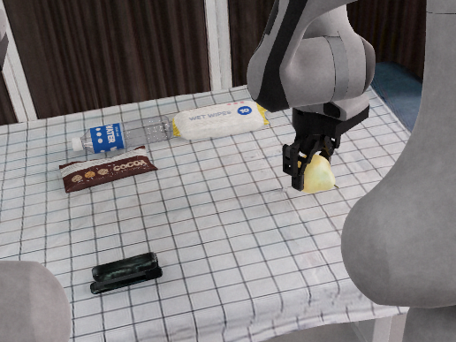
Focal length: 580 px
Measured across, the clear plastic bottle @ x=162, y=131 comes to 5.9 cm.
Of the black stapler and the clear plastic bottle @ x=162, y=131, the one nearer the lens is the black stapler.
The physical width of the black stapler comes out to 4.7 cm.
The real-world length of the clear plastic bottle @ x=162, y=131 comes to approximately 20.5 cm.
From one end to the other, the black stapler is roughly 10.7 cm.
